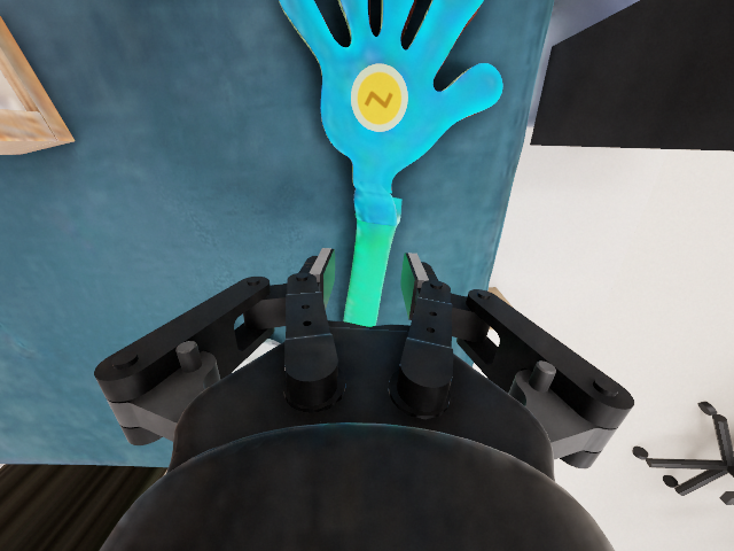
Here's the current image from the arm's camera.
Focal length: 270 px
Is the surface at <195, 366> nearer to the point the photo was taken from than the surface at <80, 55>?
[A] Yes
[B] No
Answer:
[A] Yes
Distance between the surface at <39, 154> and the surface at <485, 2> please
[A] 1369 millimetres
[B] 318 millimetres
[C] 153 millimetres
[D] 660 millimetres
Answer:
[B] 318 millimetres
Which is further off, the surface at <39, 154> or the surface at <602, 412>?
[A] the surface at <602, 412>
[B] the surface at <39, 154>
Answer:
[B] the surface at <39, 154>
